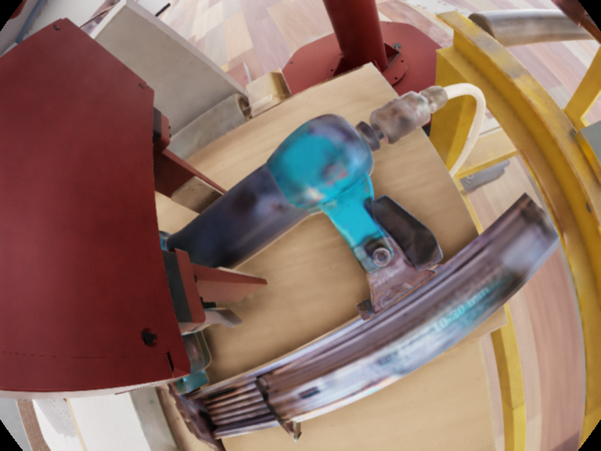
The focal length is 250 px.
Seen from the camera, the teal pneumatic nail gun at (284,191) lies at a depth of 116 millimeters.
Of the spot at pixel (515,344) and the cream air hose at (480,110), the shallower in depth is the cream air hose at (480,110).
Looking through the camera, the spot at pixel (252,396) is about 125 millimeters away.
